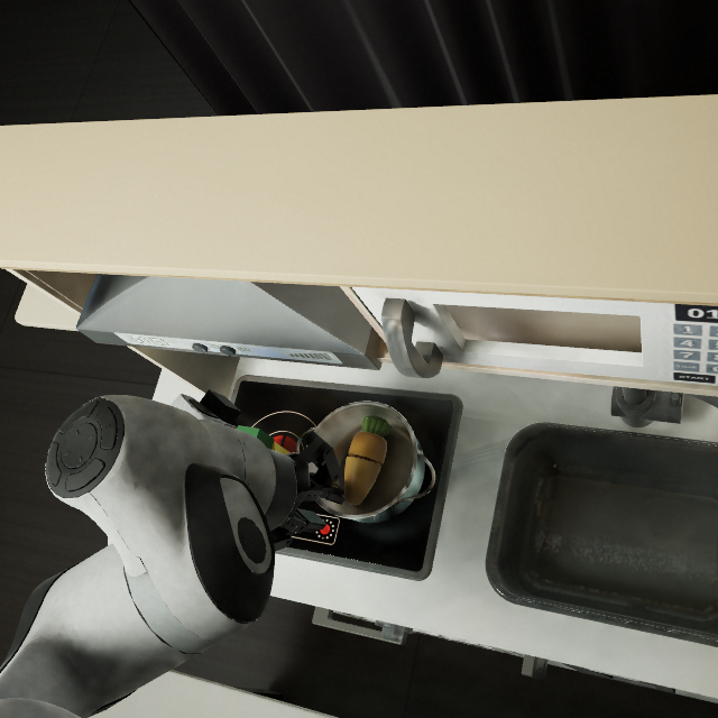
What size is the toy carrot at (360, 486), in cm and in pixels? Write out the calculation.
Physical size ≈ 4.7 cm
Edges: (358, 504), (364, 459)
Size in the image = √((364 - 358)² + (504 - 459)²) = 45 px
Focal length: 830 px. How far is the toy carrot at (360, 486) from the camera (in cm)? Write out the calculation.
Depth = focal length × physical size / size in the image = 830 × 4.7 / 45 = 86.7 cm
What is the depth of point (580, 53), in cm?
142.1
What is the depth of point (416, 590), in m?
0.81
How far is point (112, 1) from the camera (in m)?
2.31
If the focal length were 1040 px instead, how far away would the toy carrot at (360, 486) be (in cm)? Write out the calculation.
Depth = focal length × physical size / size in the image = 1040 × 4.7 / 45 = 108.6 cm
